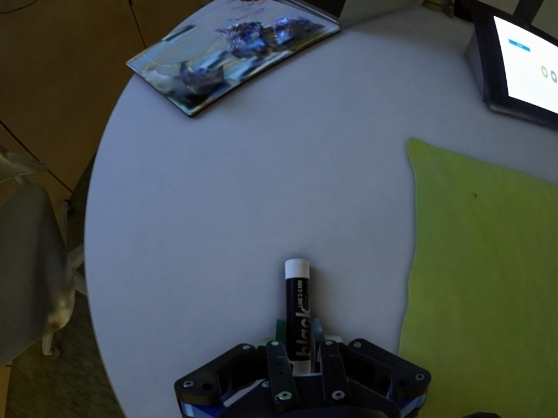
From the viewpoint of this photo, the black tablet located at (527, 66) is 31 cm away.
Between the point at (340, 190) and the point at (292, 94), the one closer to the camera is the point at (340, 190).
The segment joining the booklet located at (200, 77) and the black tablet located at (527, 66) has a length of 53 cm.
